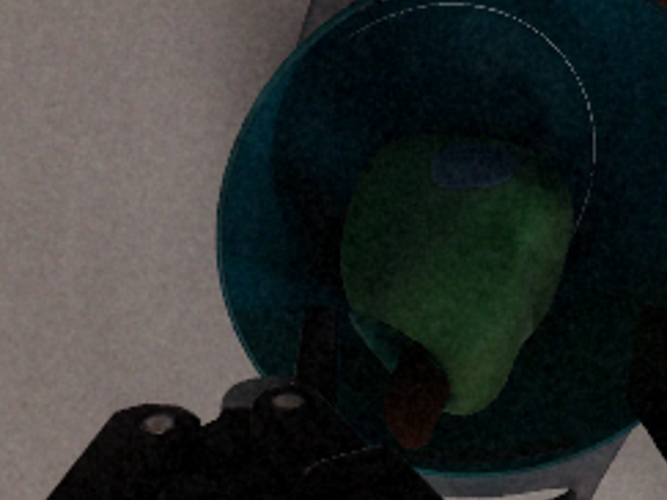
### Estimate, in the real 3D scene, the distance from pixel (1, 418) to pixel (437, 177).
18.0 cm

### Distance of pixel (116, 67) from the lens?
24.3 cm

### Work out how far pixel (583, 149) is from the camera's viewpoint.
24.6 cm

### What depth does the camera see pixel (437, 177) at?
20.5 cm

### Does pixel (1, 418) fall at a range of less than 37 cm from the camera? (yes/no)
yes

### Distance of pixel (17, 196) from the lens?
25.6 cm

